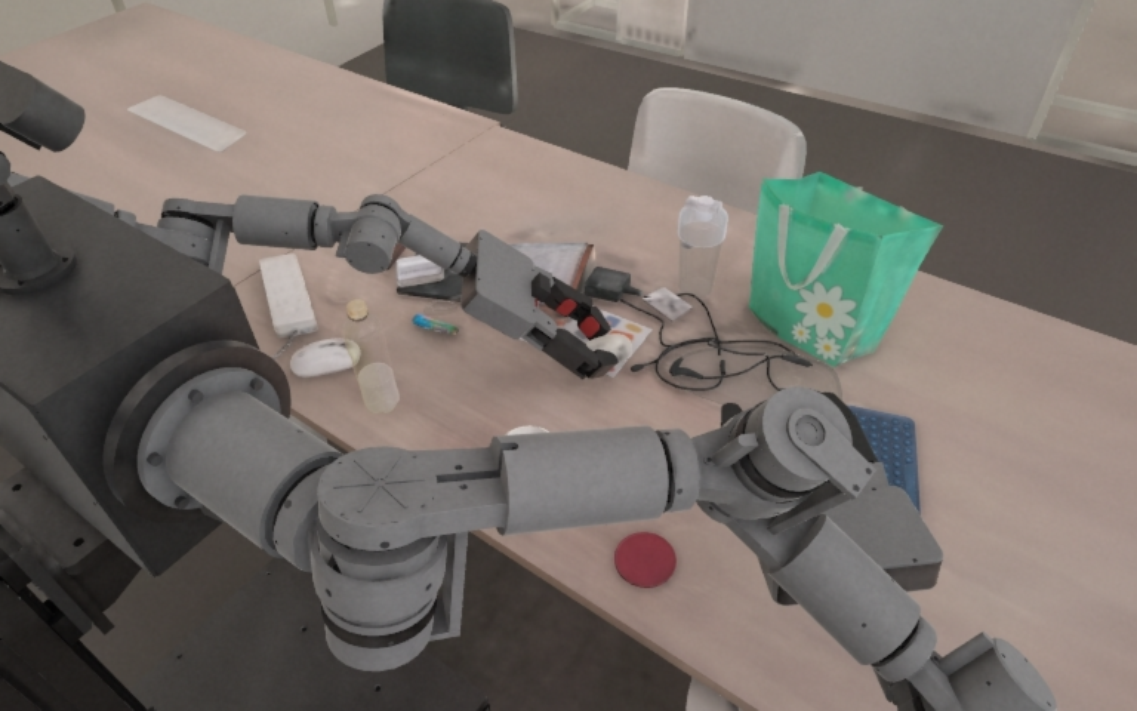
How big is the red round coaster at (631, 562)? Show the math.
Physical size ≈ 8.7 cm
Opposite edges: (614, 559), (676, 559)
Size in pixels = 676 - 614 = 62 px
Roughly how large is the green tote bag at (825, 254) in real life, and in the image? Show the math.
Physical size ≈ 29.9 cm
Opposite edges: (783, 340), (860, 186)
Size in pixels = √((860 - 783)² + (340 - 186)²) = 172 px
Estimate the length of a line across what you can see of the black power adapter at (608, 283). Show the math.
Physical size ≈ 11.0 cm
Opposite edges: (587, 279), (642, 292)
Size in pixels = √((642 - 587)² + (292 - 279)²) = 57 px
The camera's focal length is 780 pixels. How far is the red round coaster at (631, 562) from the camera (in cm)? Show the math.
Distance from the camera = focal length × physical size / size in pixels = 780 × 8.7 / 62 = 109.5 cm
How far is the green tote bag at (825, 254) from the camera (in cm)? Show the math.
Distance from the camera = focal length × physical size / size in pixels = 780 × 29.9 / 172 = 135.6 cm
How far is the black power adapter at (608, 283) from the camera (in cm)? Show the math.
Distance from the camera = focal length × physical size / size in pixels = 780 × 11.0 / 57 = 150.5 cm
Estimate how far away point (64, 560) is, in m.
0.758
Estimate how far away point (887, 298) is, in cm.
133.5
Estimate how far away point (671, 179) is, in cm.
197.7
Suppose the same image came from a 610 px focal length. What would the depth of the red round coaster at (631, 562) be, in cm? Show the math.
Distance from the camera = focal length × physical size / size in pixels = 610 × 8.7 / 62 = 85.6 cm
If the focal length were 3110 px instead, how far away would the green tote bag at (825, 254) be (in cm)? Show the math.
Distance from the camera = focal length × physical size / size in pixels = 3110 × 29.9 / 172 = 540.6 cm
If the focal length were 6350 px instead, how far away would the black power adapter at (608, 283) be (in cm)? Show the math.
Distance from the camera = focal length × physical size / size in pixels = 6350 × 11.0 / 57 = 1225.4 cm
